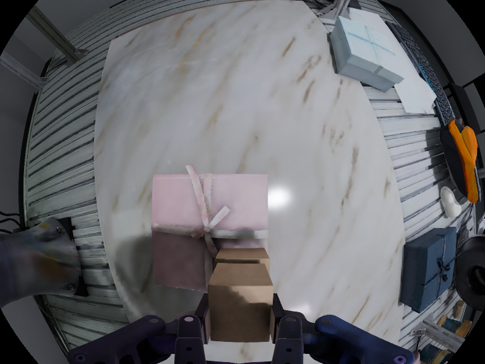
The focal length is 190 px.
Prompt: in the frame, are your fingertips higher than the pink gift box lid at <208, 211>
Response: No.

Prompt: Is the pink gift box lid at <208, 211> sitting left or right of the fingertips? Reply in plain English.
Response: Compared with the jaws, the pink gift box lid at <208, 211> is off to the left.

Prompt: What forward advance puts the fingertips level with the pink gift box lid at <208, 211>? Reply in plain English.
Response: The approach depth from the fingertips to the pink gift box lid at <208, 211> is about 88 millimetres.

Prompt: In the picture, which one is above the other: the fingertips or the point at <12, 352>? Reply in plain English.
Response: In the picture, the fingertips are above the point at <12, 352>.

